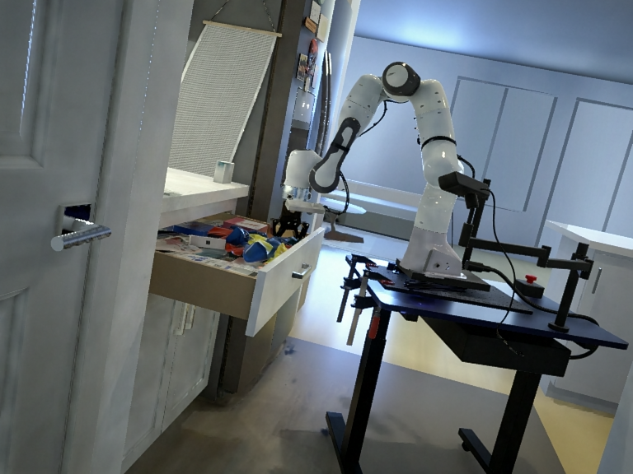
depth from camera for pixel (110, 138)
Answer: 0.89 meters
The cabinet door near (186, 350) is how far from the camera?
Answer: 1.80 meters
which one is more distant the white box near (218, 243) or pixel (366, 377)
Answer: Pixel (366, 377)
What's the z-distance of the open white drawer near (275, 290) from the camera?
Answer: 1.32 meters
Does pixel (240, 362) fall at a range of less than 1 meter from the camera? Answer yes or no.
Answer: No
